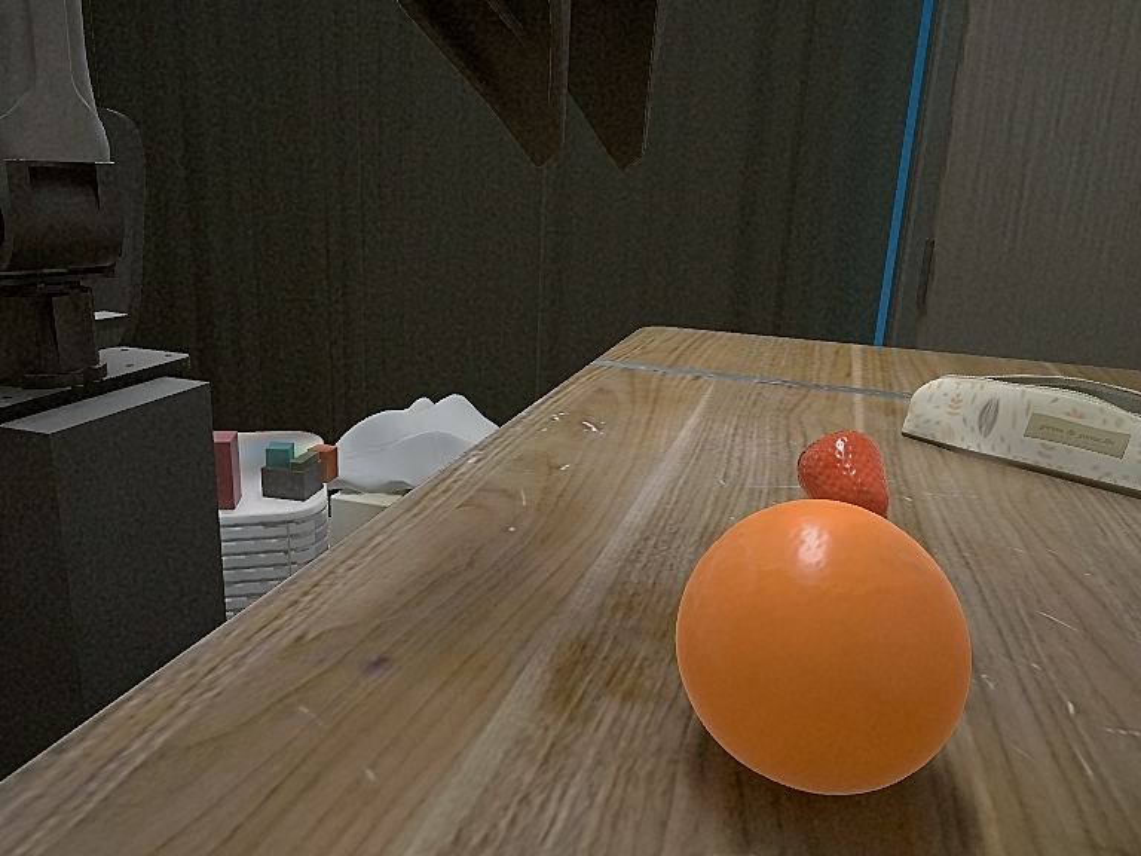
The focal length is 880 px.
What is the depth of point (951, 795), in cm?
23.4
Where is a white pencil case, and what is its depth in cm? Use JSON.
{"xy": [1021, 427], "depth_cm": 51.4}
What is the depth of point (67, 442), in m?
0.515
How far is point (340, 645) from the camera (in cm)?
29.3
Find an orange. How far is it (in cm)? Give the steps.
Position in the image: (785, 666)
Edges: (725, 748), (924, 549)
Apparent size = √((924 - 725)² + (748 - 549)²) = 281 px
Actual size ≈ 7.0 cm
Depth = focal length · actual size / apparent size = 880 · 7.0 / 281 = 21.9 cm
